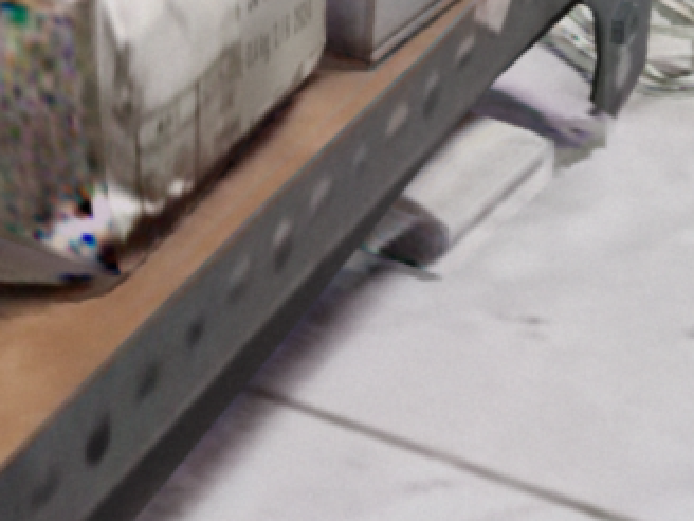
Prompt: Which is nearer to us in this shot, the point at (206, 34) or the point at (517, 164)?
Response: the point at (206, 34)

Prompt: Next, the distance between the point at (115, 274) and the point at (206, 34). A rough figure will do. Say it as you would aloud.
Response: six centimetres

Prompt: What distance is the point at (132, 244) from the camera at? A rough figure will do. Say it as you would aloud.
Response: fifty-five centimetres

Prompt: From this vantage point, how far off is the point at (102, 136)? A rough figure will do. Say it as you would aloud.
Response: fifty-two centimetres

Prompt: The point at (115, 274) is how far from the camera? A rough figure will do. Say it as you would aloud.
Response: fifty-four centimetres

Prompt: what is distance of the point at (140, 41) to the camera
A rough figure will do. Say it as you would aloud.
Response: fifty-two centimetres

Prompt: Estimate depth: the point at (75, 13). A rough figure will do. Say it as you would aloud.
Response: forty-nine centimetres

